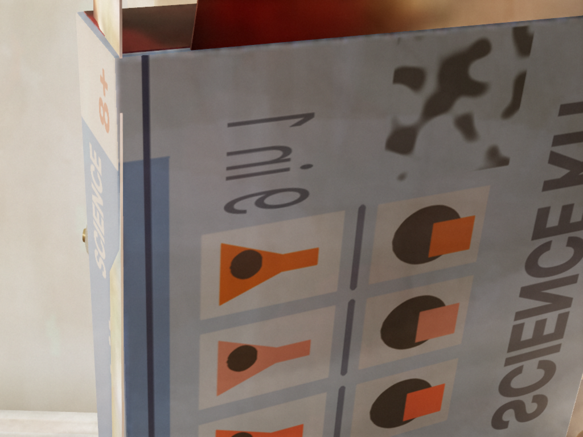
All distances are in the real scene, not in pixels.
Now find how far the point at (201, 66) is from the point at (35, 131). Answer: 945 millimeters
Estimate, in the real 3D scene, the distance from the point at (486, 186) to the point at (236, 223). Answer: 88 millimeters
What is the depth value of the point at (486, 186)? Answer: 302 millimeters
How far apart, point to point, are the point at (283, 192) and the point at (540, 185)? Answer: 98 millimeters
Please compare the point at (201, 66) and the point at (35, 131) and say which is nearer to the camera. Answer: the point at (201, 66)
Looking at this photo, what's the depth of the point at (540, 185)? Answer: 313 millimeters
